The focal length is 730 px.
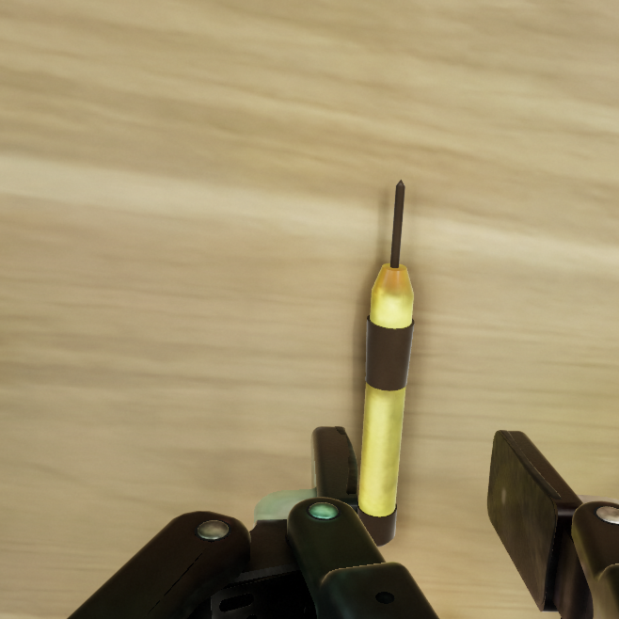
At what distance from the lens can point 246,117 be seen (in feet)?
0.64

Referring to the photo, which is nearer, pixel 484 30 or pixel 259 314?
pixel 484 30

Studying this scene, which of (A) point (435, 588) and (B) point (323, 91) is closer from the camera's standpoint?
(B) point (323, 91)

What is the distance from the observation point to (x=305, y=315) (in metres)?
0.22

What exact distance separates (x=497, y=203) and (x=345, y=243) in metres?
0.04

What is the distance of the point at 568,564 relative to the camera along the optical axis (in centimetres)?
13.1

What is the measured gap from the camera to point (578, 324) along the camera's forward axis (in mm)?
222

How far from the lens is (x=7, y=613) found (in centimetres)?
25.8

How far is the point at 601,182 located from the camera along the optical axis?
0.20m

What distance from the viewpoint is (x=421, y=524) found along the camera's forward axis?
250mm

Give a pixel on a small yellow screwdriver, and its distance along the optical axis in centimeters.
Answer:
(386, 309), 20.4 centimeters

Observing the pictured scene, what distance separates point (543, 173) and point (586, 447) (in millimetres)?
94

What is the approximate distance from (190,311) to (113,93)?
0.211ft

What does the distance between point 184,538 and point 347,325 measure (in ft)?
0.37

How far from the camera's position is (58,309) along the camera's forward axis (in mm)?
213

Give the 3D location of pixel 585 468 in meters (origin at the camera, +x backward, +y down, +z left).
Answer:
(-0.243, 0.052, -0.091)

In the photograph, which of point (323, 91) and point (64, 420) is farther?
point (64, 420)

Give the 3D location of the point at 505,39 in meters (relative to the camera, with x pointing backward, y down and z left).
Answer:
(-0.189, -0.070, -0.051)
